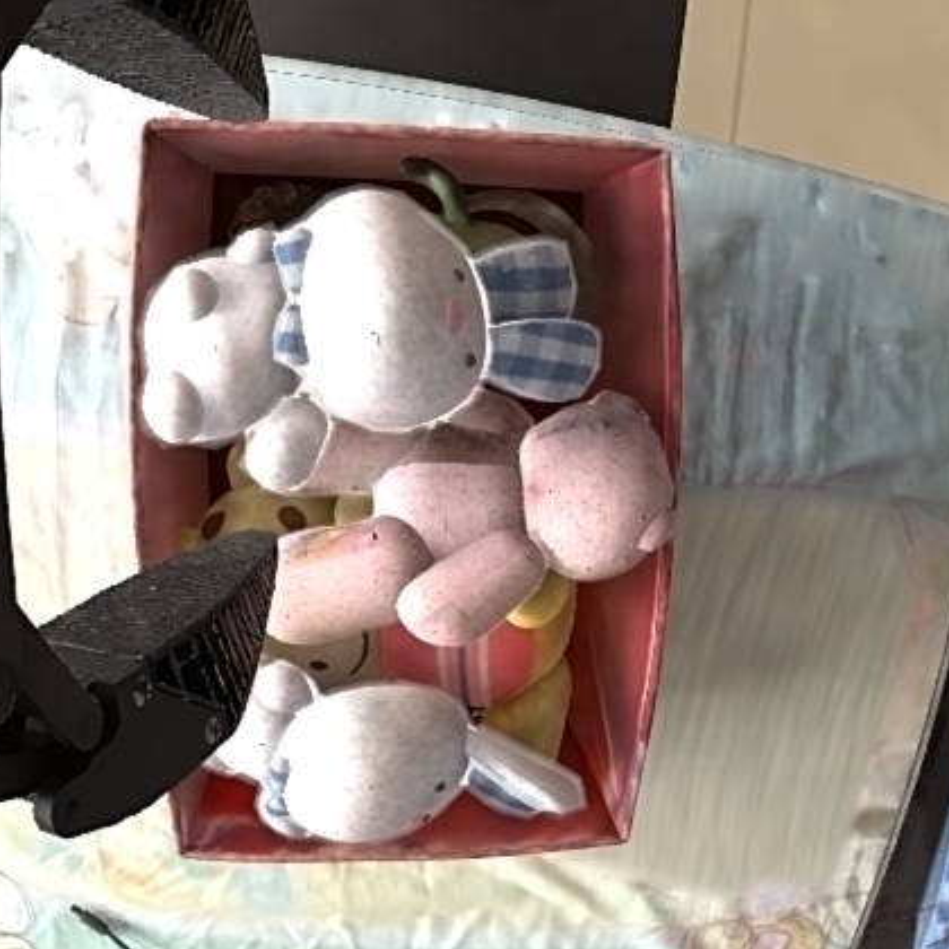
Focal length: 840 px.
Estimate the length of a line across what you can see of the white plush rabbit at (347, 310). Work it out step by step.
Physical span ≈ 7.2 cm
Edge pixels: (311, 205), (390, 435)
Span in pixels = √((390 - 311)² + (435 - 205)²) = 243 px
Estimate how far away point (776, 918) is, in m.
0.487
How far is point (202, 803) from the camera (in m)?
0.307
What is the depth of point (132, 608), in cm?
13.1
